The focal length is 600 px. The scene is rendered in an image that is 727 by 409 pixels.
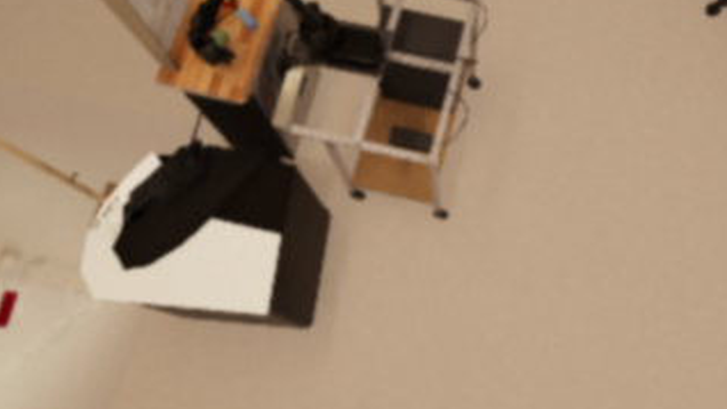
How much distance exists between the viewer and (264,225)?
1.646m

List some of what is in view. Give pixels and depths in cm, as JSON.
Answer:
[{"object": "black jacket", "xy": [172, 211], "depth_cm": 165.7}]

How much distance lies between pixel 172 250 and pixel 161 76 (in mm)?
485

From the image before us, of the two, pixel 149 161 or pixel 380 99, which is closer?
pixel 149 161

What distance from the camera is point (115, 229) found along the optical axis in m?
1.695

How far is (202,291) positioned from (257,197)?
280 millimetres

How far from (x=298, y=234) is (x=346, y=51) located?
53.0cm

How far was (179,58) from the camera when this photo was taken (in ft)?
5.820

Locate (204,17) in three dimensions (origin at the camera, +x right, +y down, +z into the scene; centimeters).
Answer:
(-36.3, -43.8, 150.3)

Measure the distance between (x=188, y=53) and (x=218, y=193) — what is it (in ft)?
1.361

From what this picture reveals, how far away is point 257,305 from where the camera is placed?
157.9 centimetres

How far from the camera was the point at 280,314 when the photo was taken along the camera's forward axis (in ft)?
5.588

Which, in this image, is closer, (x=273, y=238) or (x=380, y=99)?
(x=273, y=238)

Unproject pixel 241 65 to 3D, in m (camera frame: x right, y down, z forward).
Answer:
(-0.328, -0.382, 1.743)

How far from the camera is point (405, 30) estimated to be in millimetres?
1786

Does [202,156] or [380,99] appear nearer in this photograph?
[202,156]

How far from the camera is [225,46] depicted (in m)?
1.718

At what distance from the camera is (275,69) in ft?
6.156
